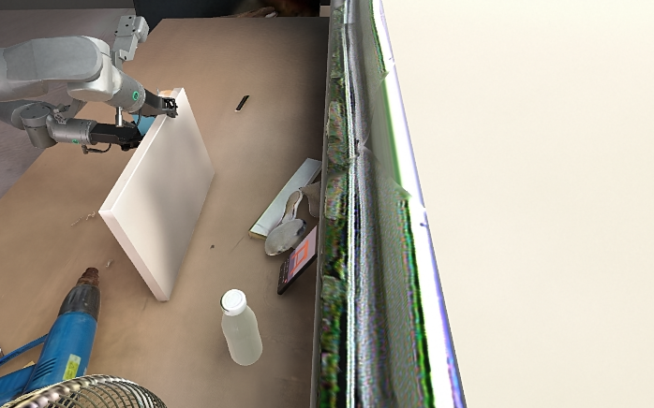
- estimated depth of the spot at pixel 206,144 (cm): 117.2
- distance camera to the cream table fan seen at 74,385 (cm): 38.0
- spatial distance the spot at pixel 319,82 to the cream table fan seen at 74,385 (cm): 123.3
